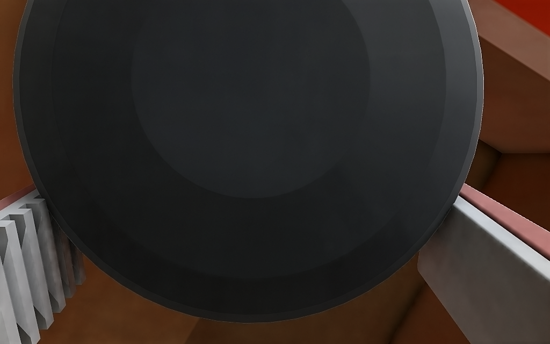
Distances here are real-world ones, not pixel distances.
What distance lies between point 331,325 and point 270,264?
0.504 ft

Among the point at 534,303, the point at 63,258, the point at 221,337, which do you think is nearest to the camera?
the point at 534,303

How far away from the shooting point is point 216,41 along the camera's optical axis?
0.050 m

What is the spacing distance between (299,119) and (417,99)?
0.018m

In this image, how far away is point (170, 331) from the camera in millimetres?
187

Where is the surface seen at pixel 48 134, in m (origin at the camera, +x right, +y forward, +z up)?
(-0.033, 0.055, 0.006)

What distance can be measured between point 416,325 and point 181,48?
17.7 cm

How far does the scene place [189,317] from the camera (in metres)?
0.187

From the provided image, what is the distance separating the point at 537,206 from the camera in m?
0.150

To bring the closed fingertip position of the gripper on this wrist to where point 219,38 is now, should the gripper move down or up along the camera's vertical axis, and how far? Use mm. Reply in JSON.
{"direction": "up", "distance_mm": 29}

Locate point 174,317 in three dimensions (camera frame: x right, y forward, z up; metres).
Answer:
(-0.050, 0.187, -0.073)

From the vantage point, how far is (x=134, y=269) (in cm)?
5.7

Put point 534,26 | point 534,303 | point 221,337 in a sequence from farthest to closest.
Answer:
1. point 221,337
2. point 534,26
3. point 534,303

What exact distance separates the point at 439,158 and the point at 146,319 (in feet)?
0.572

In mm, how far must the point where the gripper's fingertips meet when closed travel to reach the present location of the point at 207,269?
18

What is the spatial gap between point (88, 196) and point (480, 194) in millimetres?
63

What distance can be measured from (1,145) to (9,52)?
1.38 inches

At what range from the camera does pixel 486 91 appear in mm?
140

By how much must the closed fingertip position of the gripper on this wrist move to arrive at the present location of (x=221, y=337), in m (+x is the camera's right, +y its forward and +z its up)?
(-0.023, 0.116, -0.072)

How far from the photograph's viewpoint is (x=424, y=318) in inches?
6.96

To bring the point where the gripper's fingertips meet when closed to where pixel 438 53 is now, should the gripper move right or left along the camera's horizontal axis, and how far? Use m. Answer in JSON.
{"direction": "right", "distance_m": 0.028}

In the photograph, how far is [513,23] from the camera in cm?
9.8

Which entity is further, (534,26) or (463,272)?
(534,26)

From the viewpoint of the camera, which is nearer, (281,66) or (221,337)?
(281,66)

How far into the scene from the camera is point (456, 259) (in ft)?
0.198

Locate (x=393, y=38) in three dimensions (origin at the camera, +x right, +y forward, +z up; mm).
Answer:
(17, 53, 19)

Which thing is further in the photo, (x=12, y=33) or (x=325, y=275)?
(x=12, y=33)
